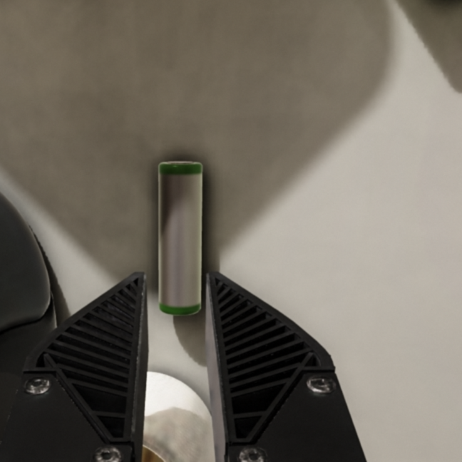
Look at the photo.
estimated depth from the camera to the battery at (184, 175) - 0.190 m.
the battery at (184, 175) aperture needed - 0.014 m.
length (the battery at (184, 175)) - 0.049 m.
